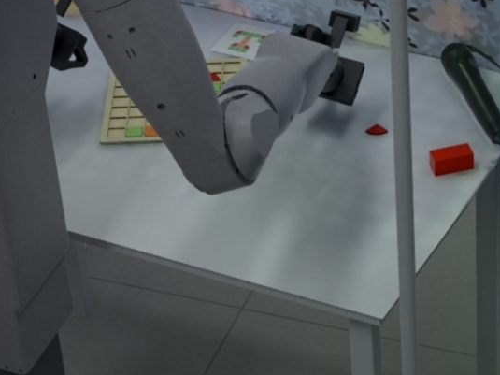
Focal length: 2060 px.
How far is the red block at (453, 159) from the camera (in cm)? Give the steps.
Real span ≈ 6.7 cm
Opposite edges: (430, 164), (473, 155)
Span in pixels = sqrt((473 - 430)^2 + (164 - 155)^2) = 44 px
Depth = focal length * real span / span in pixels = 2060 * 6.7 / 44 = 313.7 cm
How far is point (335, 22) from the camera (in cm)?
317.2
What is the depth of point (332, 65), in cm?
303.3
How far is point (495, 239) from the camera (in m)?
3.383
